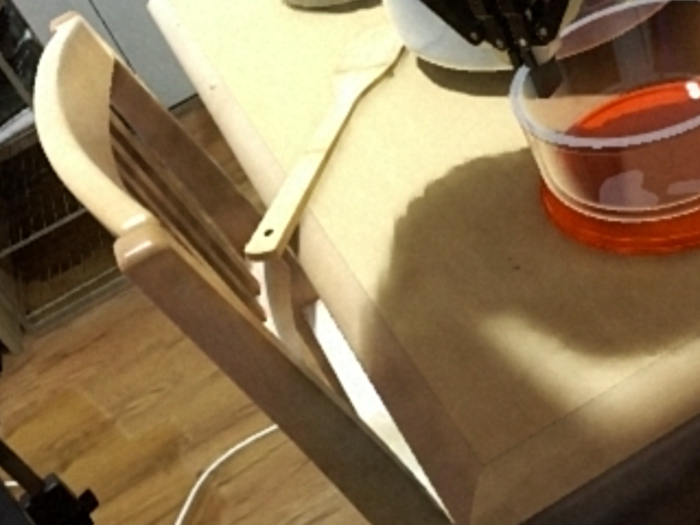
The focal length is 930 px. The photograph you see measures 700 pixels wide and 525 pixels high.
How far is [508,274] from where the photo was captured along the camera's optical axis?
1.796 feet

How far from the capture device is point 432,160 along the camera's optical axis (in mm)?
665

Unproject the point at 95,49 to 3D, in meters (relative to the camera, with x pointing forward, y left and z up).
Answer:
(0.879, 0.235, 0.197)

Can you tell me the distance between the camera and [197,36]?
39.41 inches

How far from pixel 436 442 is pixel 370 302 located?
123mm

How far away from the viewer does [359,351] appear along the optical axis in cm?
56.2

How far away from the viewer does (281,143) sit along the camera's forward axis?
76.5 cm

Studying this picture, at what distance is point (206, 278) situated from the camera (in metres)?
0.564

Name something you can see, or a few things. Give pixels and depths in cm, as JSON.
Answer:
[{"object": "clear bowl", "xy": [652, 121], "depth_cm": 58.0}, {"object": "wooden spatula", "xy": [368, 66], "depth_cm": 79.2}]

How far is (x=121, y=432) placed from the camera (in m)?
1.799

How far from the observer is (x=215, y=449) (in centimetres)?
166.7

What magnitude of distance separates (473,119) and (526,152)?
0.069 metres

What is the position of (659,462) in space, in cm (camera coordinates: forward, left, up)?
(49.3, -16.8, -10.8)
